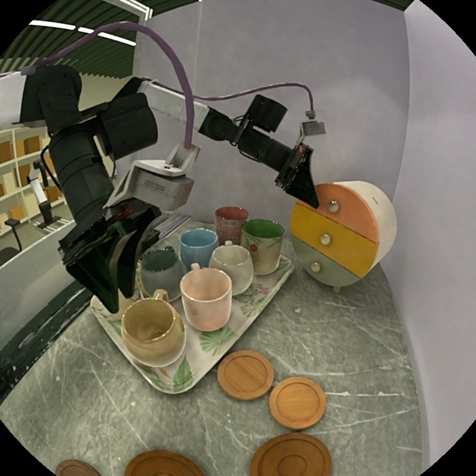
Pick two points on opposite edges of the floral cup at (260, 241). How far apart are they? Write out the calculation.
Physical span ≈ 14.2 cm
Edges: (256, 273), (264, 220)
Span in the image = √((264 − 256)² + (273 − 220)²) = 54 px
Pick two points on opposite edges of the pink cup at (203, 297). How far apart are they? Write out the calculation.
Physical span ≈ 8.2 cm
Edges: (181, 297), (231, 297)
Span in the image = 231 − 181 = 50 px
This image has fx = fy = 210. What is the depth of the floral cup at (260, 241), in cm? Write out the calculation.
Depth = focal length × physical span ÷ span in the image = 210 × 14.2 ÷ 54 = 55.2 cm
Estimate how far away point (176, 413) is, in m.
0.215
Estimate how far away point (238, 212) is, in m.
0.578
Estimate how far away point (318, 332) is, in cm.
36.1
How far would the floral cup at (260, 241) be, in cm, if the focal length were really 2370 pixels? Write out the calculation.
Depth = focal length × physical span ÷ span in the image = 2370 × 14.2 ÷ 54 = 623.2 cm
